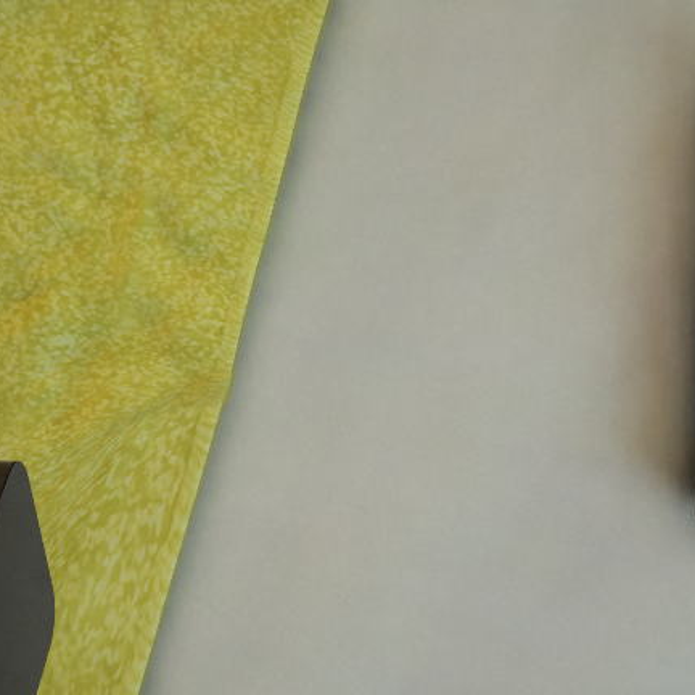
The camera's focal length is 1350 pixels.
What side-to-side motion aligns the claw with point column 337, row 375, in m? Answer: It's 0.031 m left.
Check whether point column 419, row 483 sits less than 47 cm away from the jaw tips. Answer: Yes
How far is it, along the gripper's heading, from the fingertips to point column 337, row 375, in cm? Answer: Looks like 18.4 cm.
